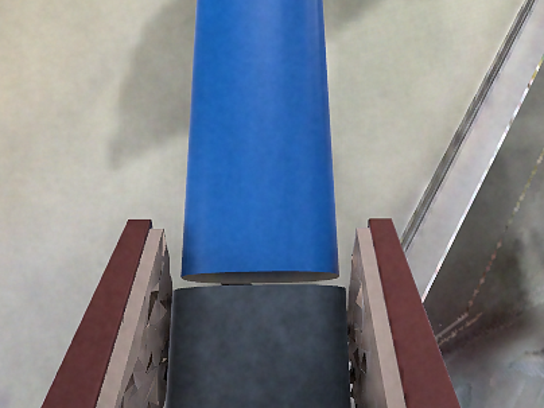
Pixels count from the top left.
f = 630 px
The 3D distance between the spot at (x=427, y=15) and the spot at (x=210, y=143) comes to 79mm.
Between the spot at (x=295, y=88) and the spot at (x=331, y=271), the distance is 28mm.
Looking through the camera, the spot at (x=210, y=143) is about 94mm away.
